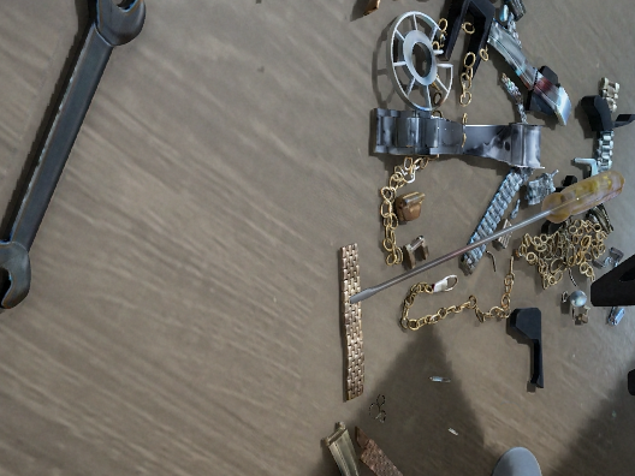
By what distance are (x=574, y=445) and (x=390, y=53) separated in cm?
24.5

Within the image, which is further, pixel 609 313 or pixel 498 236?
pixel 609 313

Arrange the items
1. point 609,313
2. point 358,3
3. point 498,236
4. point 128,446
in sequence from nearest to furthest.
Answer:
point 128,446, point 358,3, point 498,236, point 609,313

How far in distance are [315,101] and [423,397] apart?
0.494ft

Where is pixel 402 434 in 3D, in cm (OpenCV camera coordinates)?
(3.8, 8.8, 74.1)

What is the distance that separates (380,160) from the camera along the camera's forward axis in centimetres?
72.6

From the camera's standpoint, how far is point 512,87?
2.604 ft

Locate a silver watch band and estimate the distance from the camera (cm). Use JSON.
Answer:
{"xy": [415, 125], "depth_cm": 72.5}

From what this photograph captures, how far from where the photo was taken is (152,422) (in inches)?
24.80

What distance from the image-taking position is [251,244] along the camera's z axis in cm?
66.8

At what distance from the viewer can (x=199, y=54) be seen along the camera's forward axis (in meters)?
0.644

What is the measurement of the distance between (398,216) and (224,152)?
0.367 ft

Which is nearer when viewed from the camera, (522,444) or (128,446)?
(128,446)

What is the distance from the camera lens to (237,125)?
0.660 metres

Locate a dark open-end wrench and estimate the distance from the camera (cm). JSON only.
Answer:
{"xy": [41, 179], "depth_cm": 58.3}

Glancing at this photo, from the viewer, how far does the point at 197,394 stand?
2.124ft

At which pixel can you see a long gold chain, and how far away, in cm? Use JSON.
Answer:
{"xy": [523, 249], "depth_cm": 80.6}

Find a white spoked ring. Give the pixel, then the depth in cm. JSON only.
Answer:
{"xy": [423, 40], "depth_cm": 73.8}

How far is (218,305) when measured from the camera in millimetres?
655

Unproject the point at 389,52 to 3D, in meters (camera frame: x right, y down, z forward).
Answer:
(0.031, -0.081, 0.720)

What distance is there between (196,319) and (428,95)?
0.163 metres
